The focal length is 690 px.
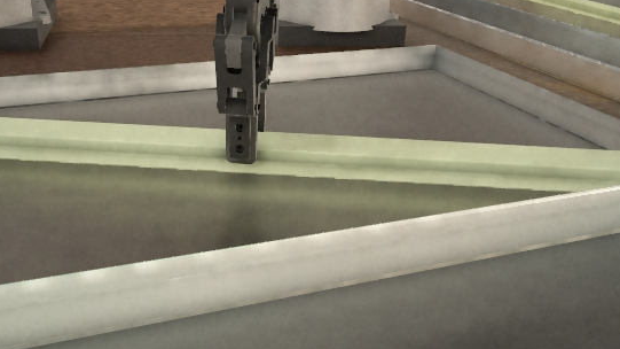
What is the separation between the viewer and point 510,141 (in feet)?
2.004

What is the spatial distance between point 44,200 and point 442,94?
0.425m

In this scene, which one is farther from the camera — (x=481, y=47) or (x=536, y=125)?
(x=481, y=47)

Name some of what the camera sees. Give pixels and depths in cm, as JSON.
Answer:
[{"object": "pale green strip", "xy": [173, 146], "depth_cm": 51.3}, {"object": "metal tray", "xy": [596, 28], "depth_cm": 92.4}]

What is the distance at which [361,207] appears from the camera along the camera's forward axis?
18.94 inches

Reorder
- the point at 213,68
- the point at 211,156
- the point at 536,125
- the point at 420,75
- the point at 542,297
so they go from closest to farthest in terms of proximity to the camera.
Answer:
the point at 542,297 → the point at 211,156 → the point at 536,125 → the point at 213,68 → the point at 420,75

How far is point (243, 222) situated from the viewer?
0.453 metres

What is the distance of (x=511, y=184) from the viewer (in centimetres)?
49.2

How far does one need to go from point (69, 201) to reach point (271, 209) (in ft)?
0.450

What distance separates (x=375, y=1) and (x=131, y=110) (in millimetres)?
398

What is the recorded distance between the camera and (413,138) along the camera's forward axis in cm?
60.7

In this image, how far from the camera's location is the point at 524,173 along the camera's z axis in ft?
1.656

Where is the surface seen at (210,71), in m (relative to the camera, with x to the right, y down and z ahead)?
(-0.102, -0.105, 0.703)

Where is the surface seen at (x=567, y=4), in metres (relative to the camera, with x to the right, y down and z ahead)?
(0.388, -0.257, 1.053)

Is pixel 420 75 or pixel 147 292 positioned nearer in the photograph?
pixel 147 292

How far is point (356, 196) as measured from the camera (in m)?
0.495

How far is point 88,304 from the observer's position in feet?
0.908

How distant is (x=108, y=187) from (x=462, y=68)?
0.438 m
